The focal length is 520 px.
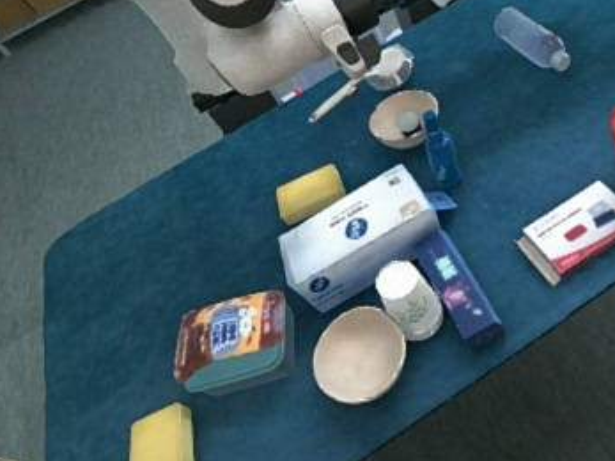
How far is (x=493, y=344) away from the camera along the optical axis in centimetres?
62.7

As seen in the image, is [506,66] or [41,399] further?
[41,399]

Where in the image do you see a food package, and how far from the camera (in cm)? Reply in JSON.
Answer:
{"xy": [204, 328], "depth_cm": 73.3}

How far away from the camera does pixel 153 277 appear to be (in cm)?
96.6

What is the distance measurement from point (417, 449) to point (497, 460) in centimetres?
20.3

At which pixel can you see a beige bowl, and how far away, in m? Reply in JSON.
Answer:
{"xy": [341, 369], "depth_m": 0.689}

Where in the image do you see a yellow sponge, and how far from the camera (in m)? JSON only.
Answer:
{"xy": [158, 442], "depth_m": 0.735}

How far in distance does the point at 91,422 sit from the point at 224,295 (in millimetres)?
245

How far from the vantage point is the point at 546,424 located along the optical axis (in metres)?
1.214

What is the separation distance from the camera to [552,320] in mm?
609

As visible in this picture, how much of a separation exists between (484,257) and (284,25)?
0.410 metres

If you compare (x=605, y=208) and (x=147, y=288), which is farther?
(x=147, y=288)

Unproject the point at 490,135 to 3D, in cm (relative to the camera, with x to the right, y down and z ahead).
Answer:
(30.2, -15.6, 81.5)

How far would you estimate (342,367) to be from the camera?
27.20 inches

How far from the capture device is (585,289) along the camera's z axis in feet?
1.995

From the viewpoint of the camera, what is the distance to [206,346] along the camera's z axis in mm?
725

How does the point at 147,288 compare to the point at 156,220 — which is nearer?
the point at 147,288

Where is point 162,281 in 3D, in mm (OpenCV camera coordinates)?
(-232, 82, 952)

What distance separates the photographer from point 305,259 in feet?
2.353

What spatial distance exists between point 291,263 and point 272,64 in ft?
0.864
